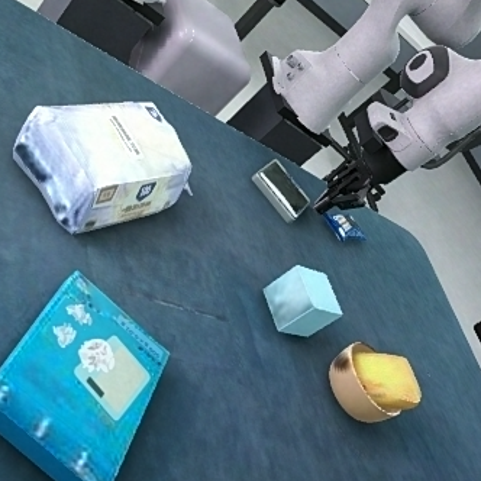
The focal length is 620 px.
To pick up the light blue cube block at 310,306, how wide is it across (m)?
~0.094 m
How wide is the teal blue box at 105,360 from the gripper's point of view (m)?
~0.131 m
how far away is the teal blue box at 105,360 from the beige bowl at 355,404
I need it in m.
~0.422 m
